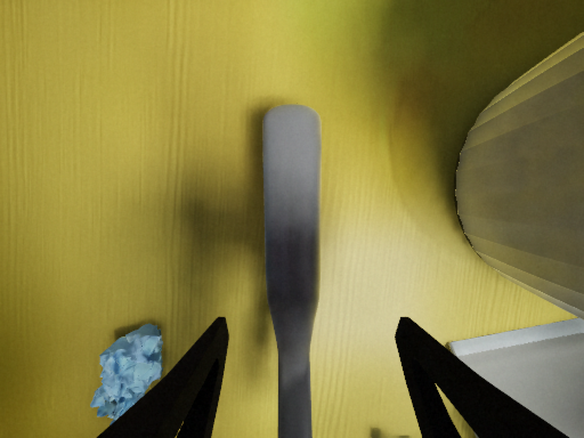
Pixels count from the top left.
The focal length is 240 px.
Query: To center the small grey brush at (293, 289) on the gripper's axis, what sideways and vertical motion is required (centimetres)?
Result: left 0.8 centimetres, then down 1.7 centimetres
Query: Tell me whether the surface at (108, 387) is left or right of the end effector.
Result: left
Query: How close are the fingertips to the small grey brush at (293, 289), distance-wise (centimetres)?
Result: approximately 4.2 centimetres
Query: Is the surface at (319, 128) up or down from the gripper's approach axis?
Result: up
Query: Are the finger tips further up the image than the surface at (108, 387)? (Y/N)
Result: Y
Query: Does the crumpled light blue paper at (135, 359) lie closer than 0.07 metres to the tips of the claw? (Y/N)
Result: N
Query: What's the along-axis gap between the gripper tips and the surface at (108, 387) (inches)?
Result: approximately 1.0 inches
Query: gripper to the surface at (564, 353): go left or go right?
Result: right
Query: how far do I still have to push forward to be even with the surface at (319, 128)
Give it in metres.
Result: approximately 0.082 metres
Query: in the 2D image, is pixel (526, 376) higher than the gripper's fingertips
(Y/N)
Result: N
